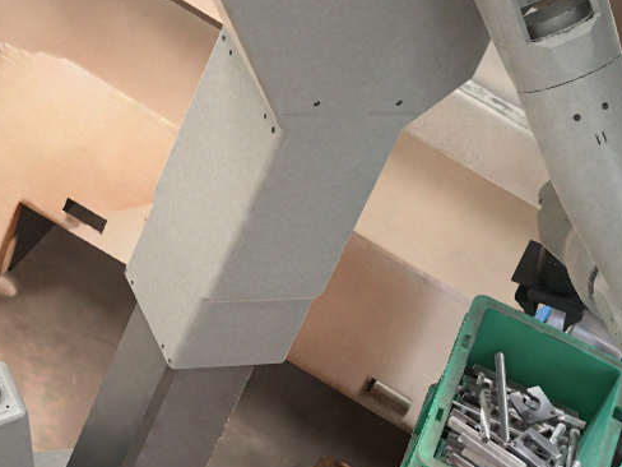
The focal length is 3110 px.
Give me the range from the camera to the spot at <286, 246>. Tell me briefly.
Answer: Somewhere near 3.52 m.
What's the 3D distance the spot at <163, 383> to the spot at <520, 408>? Tell me briefly.
Answer: About 0.42 m, straight-line.
Distance of the spot at <163, 383> from camera < 5 m? Reply YES or NO.
Answer: YES.
How far from the camera would you say the spot at <158, 425> is? Tell me briefly.
Answer: I'd estimate 3.72 m.
